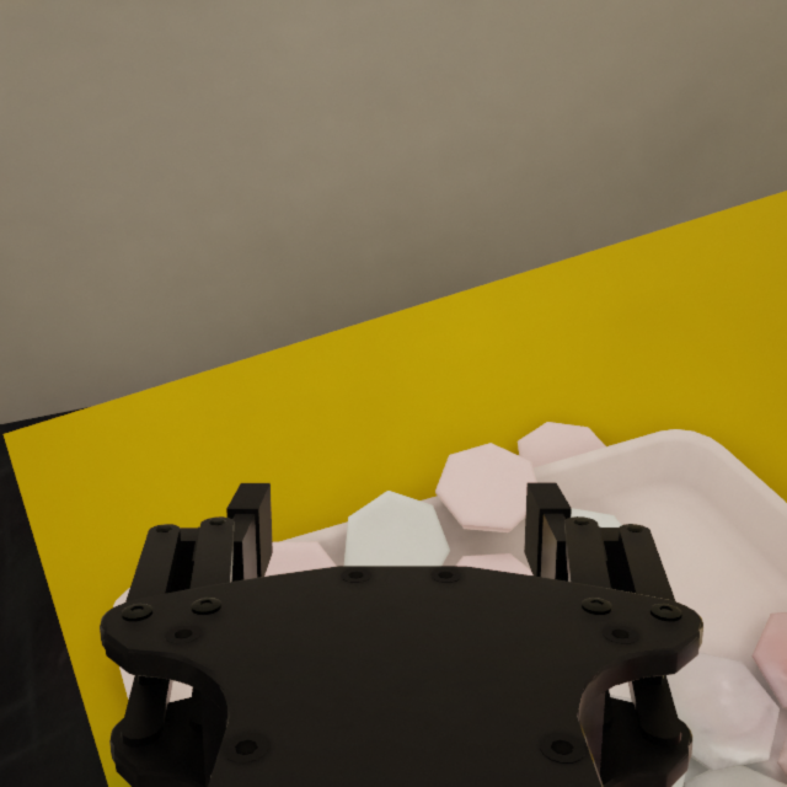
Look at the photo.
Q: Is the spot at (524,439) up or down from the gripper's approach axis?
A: down
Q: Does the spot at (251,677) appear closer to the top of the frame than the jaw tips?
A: no
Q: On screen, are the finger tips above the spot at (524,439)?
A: no
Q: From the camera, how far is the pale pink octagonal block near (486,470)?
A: about 14.9 inches
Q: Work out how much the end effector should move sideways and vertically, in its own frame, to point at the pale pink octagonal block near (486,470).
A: right: 1.7 inches / down: 1.9 inches
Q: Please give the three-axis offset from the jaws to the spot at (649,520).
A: right: 4.8 inches / down: 2.9 inches / forward: 7.2 inches
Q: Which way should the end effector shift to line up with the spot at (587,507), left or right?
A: right
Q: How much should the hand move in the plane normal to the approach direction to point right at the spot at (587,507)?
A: right: 3.6 inches / down: 2.7 inches
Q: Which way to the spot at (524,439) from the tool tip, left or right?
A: right
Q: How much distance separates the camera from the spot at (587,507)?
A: about 15.4 inches
